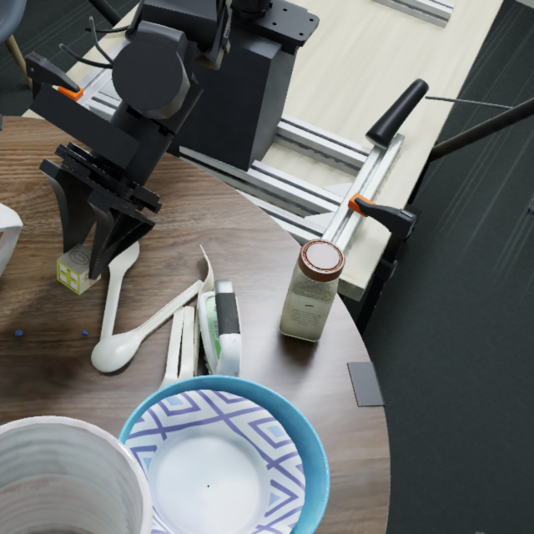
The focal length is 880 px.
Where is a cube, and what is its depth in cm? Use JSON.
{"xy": [71, 265], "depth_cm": 82.1}
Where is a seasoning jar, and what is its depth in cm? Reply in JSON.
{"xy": [298, 307], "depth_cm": 84.6}
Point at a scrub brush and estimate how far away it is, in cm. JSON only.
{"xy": [212, 310], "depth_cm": 85.7}
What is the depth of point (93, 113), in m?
0.698
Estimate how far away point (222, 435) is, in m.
0.765
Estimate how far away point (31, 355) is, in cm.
82.5
